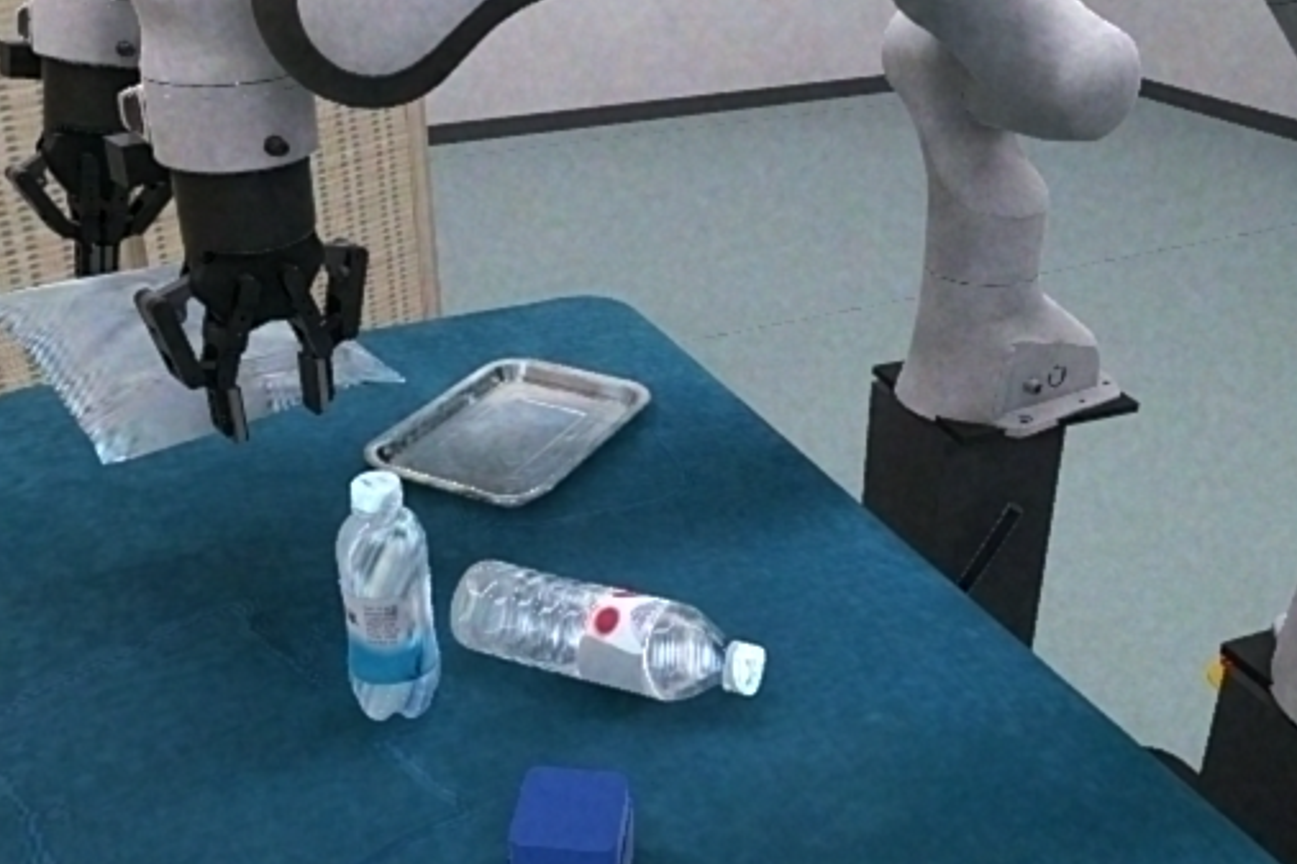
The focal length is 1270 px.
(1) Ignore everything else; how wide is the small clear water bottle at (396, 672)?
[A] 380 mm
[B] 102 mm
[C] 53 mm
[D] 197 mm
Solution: C
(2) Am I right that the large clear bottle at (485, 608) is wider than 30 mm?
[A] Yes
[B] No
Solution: A
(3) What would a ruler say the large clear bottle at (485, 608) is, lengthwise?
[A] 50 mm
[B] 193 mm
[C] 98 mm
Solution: B
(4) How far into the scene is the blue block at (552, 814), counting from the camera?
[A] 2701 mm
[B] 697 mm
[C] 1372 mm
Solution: B
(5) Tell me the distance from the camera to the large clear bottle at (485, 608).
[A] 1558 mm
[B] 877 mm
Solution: B
